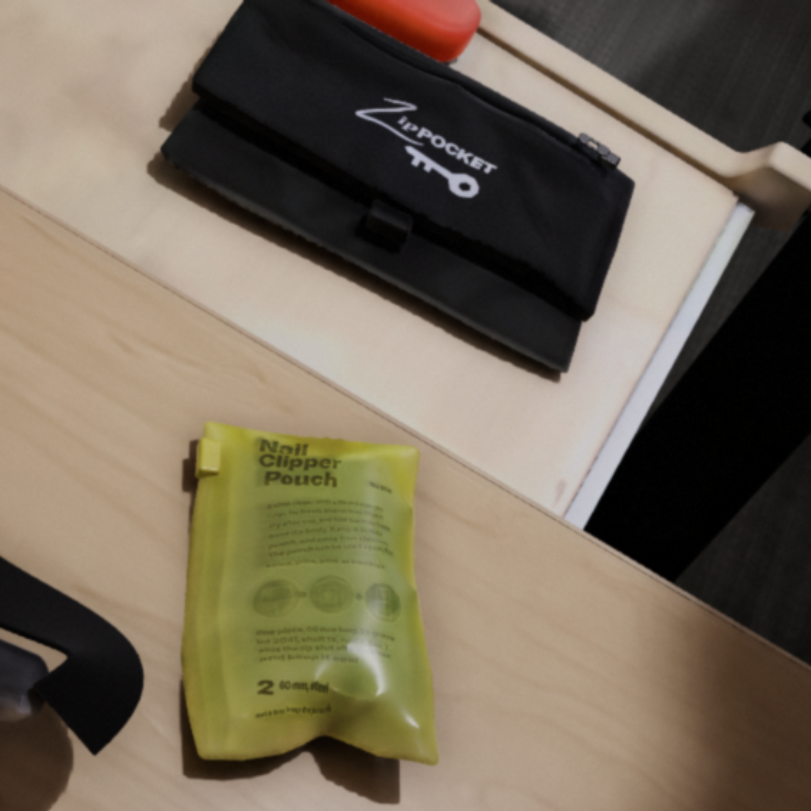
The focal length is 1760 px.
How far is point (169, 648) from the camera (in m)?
0.450
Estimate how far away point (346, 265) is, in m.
0.641
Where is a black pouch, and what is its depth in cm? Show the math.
Position in the image: (337, 135)
Edge pixels: (200, 63), (607, 271)
Apparent size = √((607 - 200)² + (271 - 63)²) = 457 px
Real size ≈ 17.0 cm
Distance = focal length · real size / apparent size = 1760 · 17.0 / 457 = 65.5 cm
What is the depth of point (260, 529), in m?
0.461
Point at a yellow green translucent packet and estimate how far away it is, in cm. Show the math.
Position in the image: (303, 638)
Edge pixels: (186, 590), (418, 595)
Apparent size = √((418 - 186)² + (595 - 590)²) = 232 px
Real size ≈ 6.0 cm
Distance = focal length · real size / apparent size = 1760 · 6.0 / 232 = 45.5 cm
